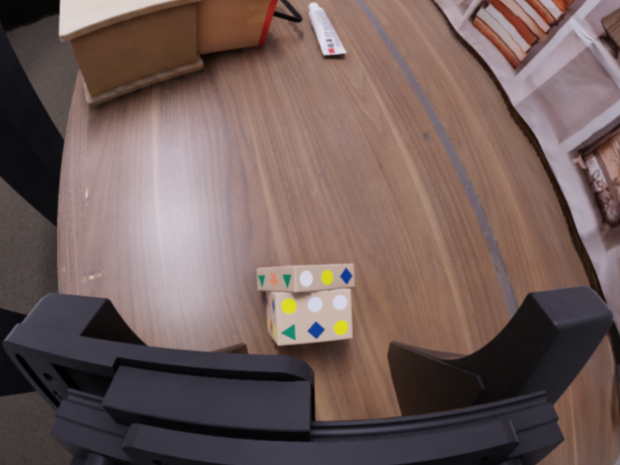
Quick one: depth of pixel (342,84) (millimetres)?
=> 395 mm or so.
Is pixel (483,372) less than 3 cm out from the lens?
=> No.
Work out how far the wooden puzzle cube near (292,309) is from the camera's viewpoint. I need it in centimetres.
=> It's roughly 22 cm from the lens.
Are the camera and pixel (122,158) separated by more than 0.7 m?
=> No.
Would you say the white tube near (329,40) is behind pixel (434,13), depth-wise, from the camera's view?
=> No.
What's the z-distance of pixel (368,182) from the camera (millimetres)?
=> 348 mm or so.
